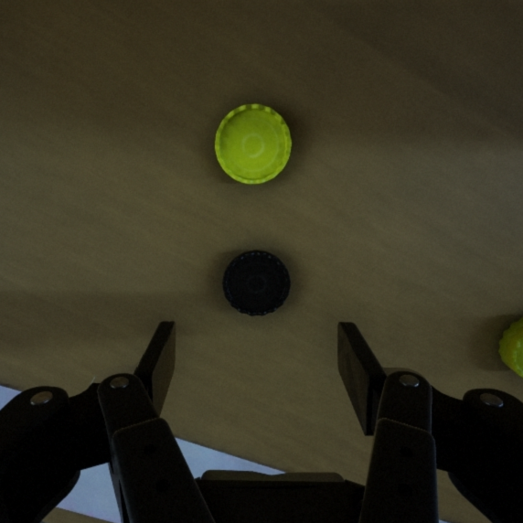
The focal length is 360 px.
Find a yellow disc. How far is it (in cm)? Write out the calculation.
Pixel: (245, 158)
Opposite edges: (253, 104), (253, 183)
Size in the image = 183 - 104 = 79 px
Real size ≈ 3.2 cm
Distance from the camera = focal length × real size / size in the image = 360 × 3.2 / 79 = 14.6 cm
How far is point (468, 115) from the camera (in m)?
0.149
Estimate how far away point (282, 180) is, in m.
0.158
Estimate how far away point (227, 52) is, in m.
0.144
